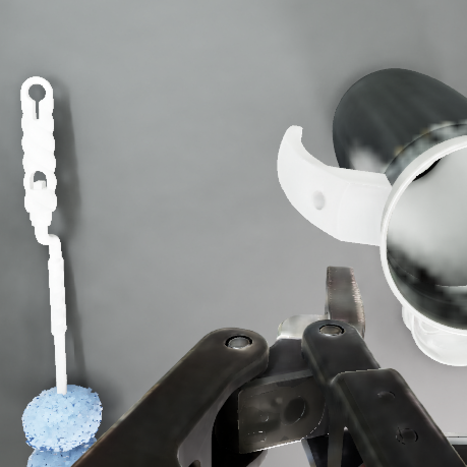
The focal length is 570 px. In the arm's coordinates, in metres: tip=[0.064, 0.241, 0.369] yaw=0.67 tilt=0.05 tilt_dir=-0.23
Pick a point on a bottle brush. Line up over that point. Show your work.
Bottle brush: at (69, 412)
Going straight down, the gripper lands at: (344, 124)
Offset right in the picture: about -0.211 m
Offset up in the picture: about -0.229 m
Picture right, in the arm's axes = (cos(yaw), sin(yaw)) = (cos(0.67), sin(0.67)) = (0.784, 0.621)
Picture up, in the arm's axes = (-sin(yaw), cos(yaw)) = (-0.621, 0.784)
Move = offset right * picture right + offset up * picture up = -0.211 * (0.784, 0.621) + (-0.229) * (-0.621, 0.784) = (-0.023, -0.311) m
New position = tip + move = (0.064, 0.241) + (-0.023, -0.311) = (0.041, -0.070) m
Distance to move = sqrt((-0.023)^2 + (-0.311)^2) = 0.312 m
Lined up to begin with (within 0.02 m)? 0.312 >= 0.02, so no
